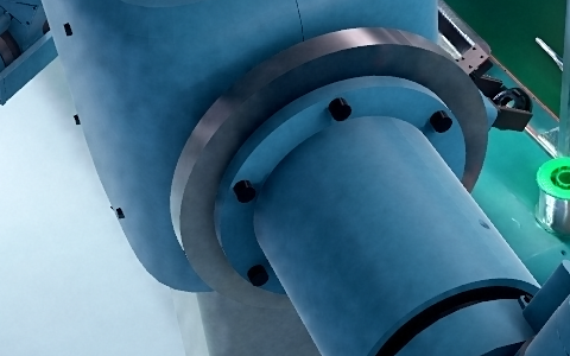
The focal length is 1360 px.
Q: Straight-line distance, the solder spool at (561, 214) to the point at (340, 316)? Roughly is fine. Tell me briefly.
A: The distance of the solder spool at (561, 214) from the point at (340, 316) is about 93 cm.
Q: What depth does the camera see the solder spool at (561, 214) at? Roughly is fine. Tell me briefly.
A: From the viewpoint of this photo, the solder spool at (561, 214) is 150 cm away.
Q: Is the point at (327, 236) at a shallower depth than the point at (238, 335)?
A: yes
